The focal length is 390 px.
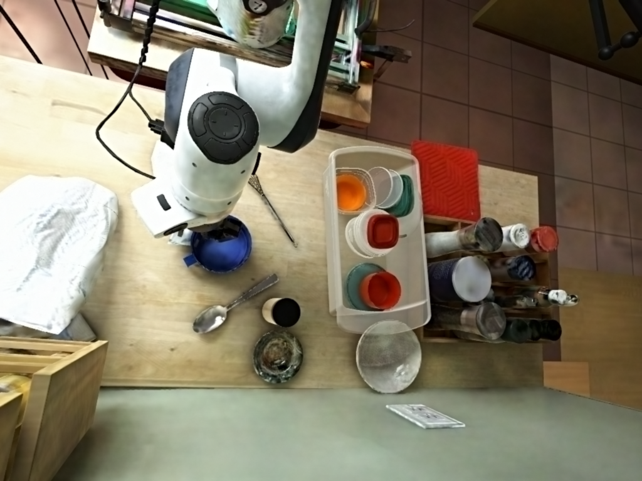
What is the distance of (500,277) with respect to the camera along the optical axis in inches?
34.67

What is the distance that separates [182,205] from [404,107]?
177.5 centimetres

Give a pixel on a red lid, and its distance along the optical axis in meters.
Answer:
(377, 231), 0.754 meters

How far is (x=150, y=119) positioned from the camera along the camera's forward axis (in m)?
0.545

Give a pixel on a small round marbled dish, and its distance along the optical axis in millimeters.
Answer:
[287,351], 755 millimeters

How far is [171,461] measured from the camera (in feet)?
1.274

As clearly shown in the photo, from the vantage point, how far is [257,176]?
788mm

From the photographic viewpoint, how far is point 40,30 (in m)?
1.517

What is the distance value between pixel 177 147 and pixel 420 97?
1.914m

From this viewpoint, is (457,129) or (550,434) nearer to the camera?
(550,434)

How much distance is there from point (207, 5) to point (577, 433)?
1.005 metres

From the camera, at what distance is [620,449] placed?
51.3cm

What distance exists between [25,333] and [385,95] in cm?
187.0

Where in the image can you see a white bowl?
[384,360]

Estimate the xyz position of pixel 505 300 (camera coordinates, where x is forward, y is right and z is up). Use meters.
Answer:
(0.831, 0.390, -0.128)

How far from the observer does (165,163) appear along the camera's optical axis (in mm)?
727

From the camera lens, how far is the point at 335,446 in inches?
18.02

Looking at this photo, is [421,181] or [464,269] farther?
[421,181]

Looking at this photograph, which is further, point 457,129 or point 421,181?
point 457,129

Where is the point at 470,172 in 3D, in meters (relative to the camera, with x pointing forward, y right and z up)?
(0.961, 0.367, 0.167)
